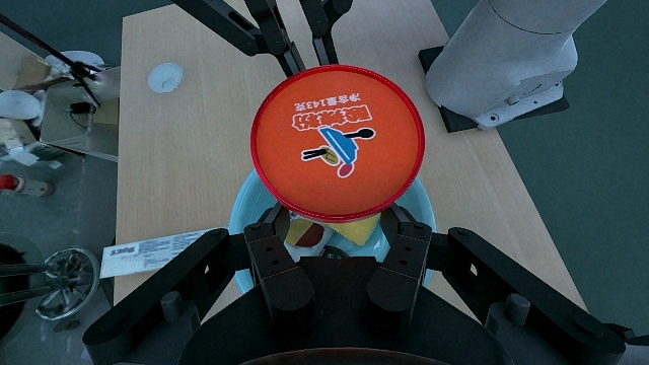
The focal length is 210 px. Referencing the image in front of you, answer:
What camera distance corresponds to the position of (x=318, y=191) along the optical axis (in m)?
0.129

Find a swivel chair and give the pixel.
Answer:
(25, 286)

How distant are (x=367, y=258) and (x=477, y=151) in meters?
0.369

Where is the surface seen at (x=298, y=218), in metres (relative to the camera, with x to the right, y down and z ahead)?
(-0.039, 0.054, 0.321)

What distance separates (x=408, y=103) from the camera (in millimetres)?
144

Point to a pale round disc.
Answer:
[164,76]

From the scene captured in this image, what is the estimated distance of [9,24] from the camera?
0.716m

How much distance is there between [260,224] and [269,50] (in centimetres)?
12.6

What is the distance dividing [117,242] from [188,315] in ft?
1.323

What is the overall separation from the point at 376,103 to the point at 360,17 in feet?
1.372

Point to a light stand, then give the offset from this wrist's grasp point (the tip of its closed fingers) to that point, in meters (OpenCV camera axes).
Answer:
(73, 67), offset (-1.054, -0.502, 0.735)

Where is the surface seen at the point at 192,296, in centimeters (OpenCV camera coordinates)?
(-5.0, 4.3, 8.0)

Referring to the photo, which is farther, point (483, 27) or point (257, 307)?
point (483, 27)

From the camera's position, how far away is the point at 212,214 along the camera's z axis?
349 mm

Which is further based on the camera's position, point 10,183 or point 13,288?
point 10,183

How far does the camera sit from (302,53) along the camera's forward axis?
0.428m

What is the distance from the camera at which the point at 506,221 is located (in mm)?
325

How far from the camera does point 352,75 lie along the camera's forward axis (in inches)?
6.11

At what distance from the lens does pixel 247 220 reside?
26.8 cm

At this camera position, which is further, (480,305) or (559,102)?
(559,102)
